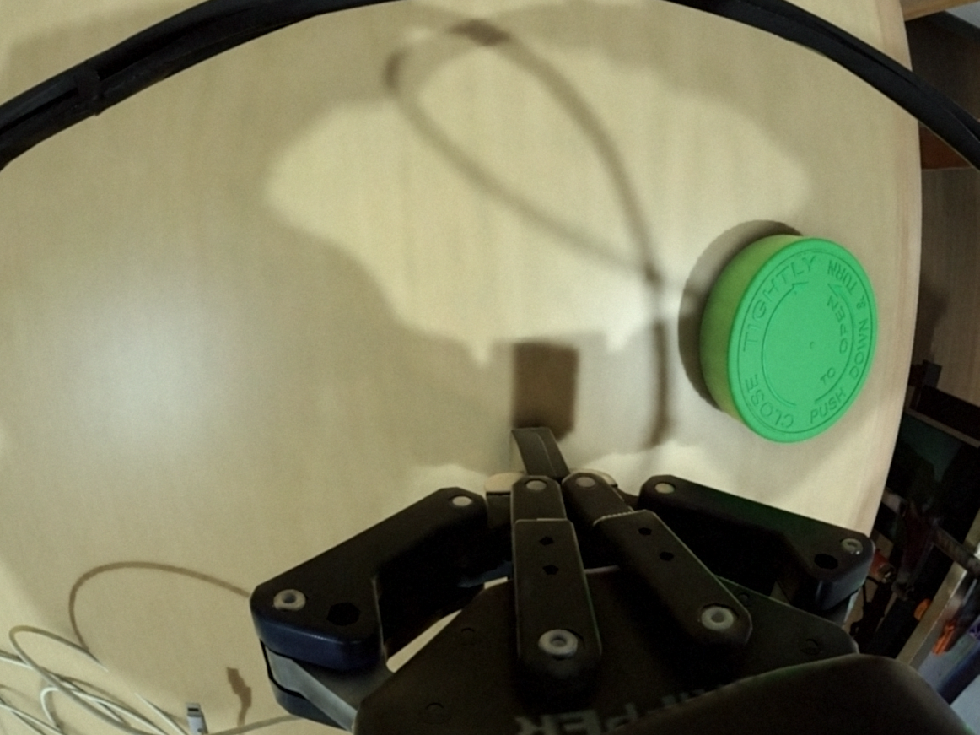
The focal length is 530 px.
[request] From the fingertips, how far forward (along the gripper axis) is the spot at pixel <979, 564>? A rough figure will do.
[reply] around 0.03m
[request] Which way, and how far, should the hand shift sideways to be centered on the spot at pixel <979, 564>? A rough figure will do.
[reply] right: 0.40m
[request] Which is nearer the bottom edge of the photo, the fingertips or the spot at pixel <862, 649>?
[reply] the spot at pixel <862, 649>
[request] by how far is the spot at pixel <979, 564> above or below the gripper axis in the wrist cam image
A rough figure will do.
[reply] down: 0.16m
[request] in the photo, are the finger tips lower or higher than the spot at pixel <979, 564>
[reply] higher
